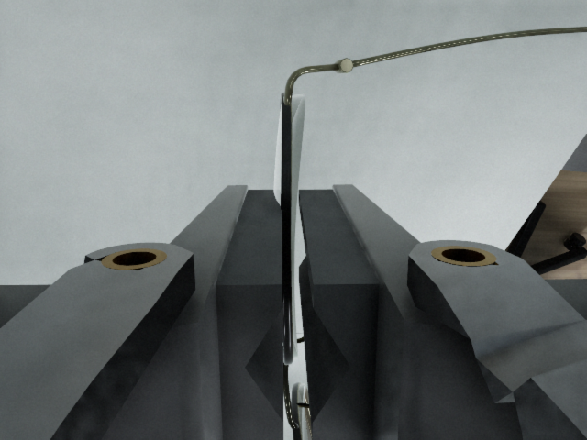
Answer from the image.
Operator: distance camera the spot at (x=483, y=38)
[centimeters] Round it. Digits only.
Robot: 10
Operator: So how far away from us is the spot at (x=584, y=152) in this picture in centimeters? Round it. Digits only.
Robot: 91
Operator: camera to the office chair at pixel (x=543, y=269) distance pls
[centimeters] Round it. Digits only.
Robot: 168
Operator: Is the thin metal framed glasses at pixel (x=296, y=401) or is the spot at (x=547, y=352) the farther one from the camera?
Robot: thin metal framed glasses at pixel (x=296, y=401)
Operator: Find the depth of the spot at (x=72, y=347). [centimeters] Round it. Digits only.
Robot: 3
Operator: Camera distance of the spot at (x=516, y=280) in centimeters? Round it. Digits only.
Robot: 4
